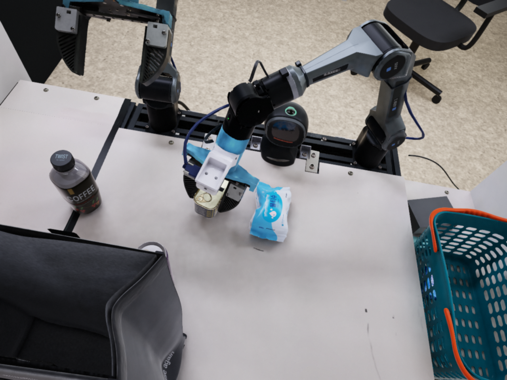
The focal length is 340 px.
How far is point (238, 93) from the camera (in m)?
0.587
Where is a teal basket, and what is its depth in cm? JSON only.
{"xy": [438, 309], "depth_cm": 72.5}
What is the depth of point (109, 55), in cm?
225.8
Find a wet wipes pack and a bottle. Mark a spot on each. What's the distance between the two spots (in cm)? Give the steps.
Wet wipes pack: pixel (275, 205), depth ≈ 76.0 cm
Bottle: pixel (85, 195), depth ≈ 70.2 cm
Offset across the image ≈ 39.2 cm
Depth offset = 76.0 − 70.2 = 5.8 cm
Straight-line distance = √(offset across the image² + depth offset²) = √(39.2² + 5.8²) = 39.6 cm
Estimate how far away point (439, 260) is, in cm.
74.4
